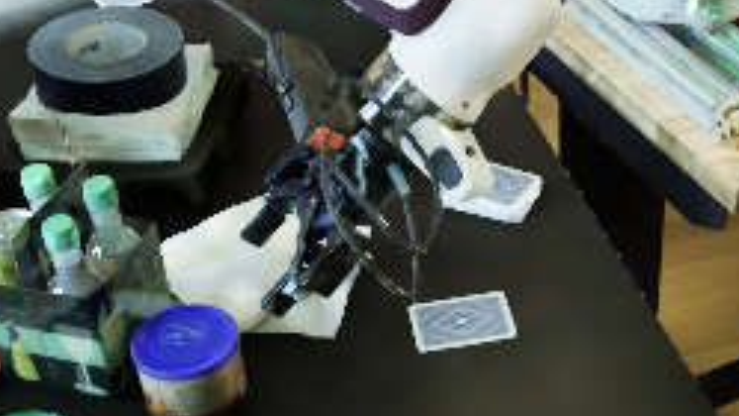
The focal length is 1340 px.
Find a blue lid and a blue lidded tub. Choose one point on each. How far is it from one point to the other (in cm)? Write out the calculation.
Blue lid: at (170, 337), depth ≈ 110.2 cm
Blue lidded tub: at (209, 393), depth ≈ 108.7 cm
Gap across the image ≈ 5.6 cm
Depth gap = 110.2 - 108.7 = 1.5 cm
Distance = √(gap across the image² + depth gap²) = √(5.6² + 1.5²) = 5.8 cm
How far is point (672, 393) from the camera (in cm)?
112.4
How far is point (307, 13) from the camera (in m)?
1.673
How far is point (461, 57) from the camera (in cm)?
98.7
